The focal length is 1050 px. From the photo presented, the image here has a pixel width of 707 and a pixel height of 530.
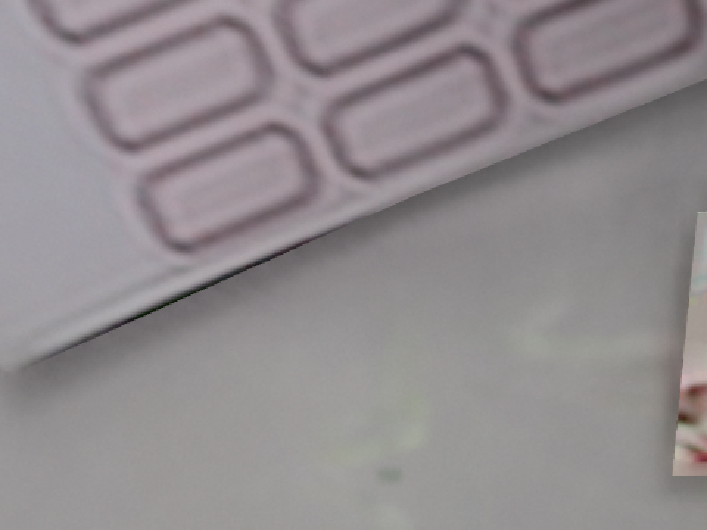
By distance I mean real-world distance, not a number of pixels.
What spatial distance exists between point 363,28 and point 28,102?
0.135ft

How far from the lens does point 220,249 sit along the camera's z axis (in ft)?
0.438

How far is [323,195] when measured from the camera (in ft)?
0.431

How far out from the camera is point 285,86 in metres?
0.126

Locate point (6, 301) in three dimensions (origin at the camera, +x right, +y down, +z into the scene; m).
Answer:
(-0.045, 0.005, 0.135)

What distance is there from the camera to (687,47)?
4.94 inches

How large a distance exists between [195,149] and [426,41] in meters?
0.031

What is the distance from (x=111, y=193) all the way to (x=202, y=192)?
0.45 inches

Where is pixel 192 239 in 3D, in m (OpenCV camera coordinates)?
(-0.020, -0.003, 0.133)

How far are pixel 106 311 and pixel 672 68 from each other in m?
0.077

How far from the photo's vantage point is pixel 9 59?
0.124m

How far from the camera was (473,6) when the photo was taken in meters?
0.123

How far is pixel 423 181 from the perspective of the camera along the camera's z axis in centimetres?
13.1

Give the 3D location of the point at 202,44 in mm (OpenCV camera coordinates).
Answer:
(-18, -26, 124)

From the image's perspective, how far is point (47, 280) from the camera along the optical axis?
13.4cm

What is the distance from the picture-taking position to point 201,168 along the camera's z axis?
0.425 ft
